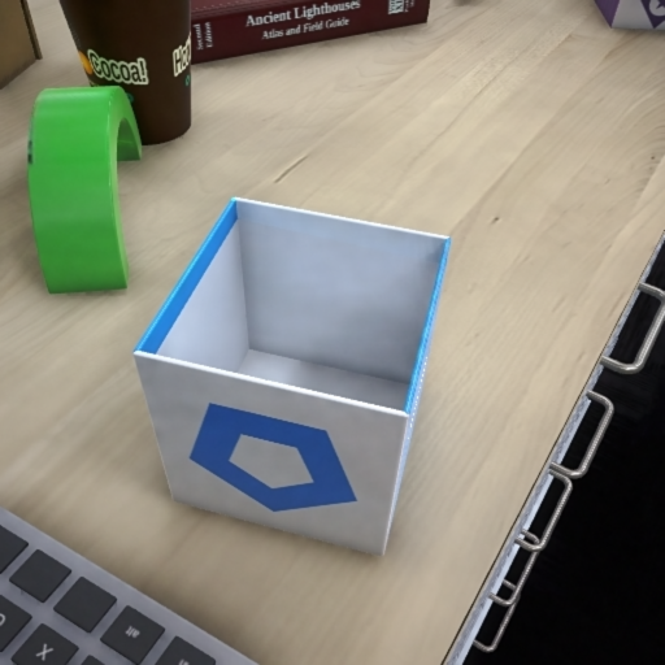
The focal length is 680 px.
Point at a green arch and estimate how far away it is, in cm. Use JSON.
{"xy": [66, 165], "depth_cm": 34.9}
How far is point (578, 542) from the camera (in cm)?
122.2
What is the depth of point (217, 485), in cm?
26.2
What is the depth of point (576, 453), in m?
1.35
